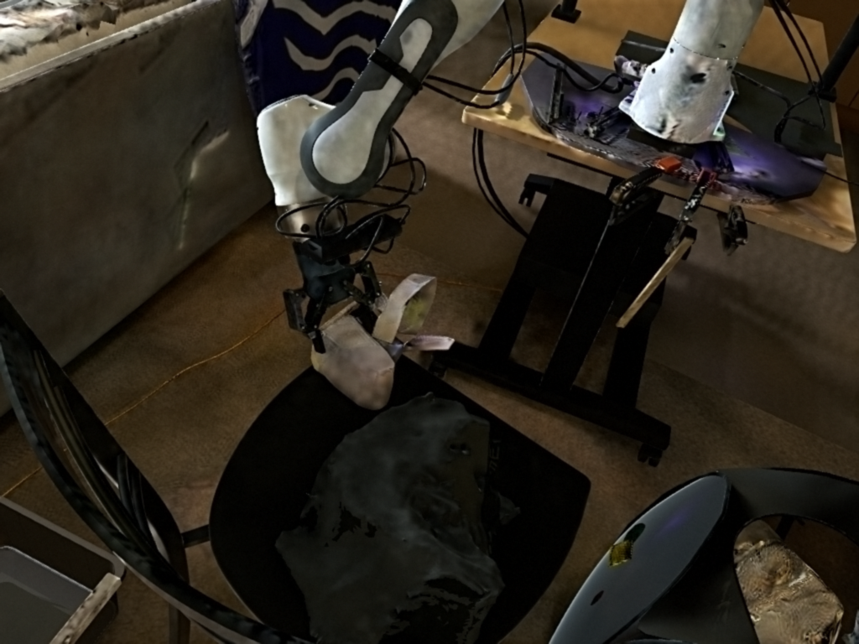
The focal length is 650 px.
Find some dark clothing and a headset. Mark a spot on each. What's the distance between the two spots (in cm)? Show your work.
Dark clothing: at (412, 463), depth ≈ 81.8 cm
Headset: at (361, 371), depth ≈ 93.5 cm
Gap across the image ≈ 13.1 cm
Depth gap = 93.5 - 81.8 = 11.7 cm
Straight-line distance = sqrt(gap across the image^2 + depth gap^2) = sqrt(13.1^2 + 11.7^2) = 17.6 cm
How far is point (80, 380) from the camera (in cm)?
150.5
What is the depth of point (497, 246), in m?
2.116
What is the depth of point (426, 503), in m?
0.793
